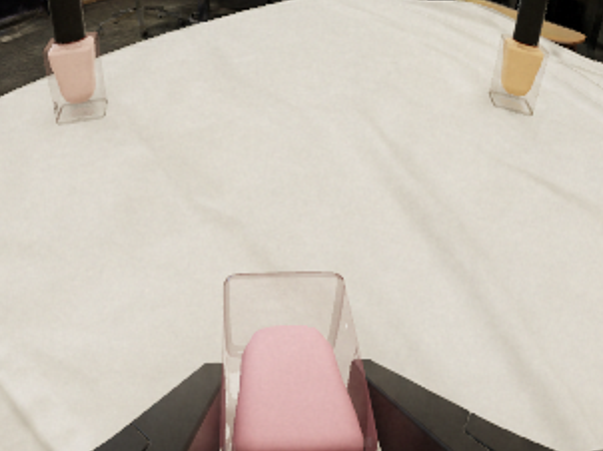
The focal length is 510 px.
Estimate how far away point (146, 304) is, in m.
0.157
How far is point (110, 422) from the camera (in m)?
0.127
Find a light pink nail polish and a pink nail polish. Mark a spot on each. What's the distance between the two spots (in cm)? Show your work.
Light pink nail polish: at (80, 98), depth ≈ 24.3 cm
Pink nail polish: at (318, 400), depth ≈ 8.6 cm
Difference across the image ≈ 15.6 cm
Depth difference = 24.3 - 8.6 = 15.7 cm
Straight-line distance = √(difference across the image² + depth difference²) = √(15.6² + 15.7²) = 22.1 cm
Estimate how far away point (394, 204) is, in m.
0.196
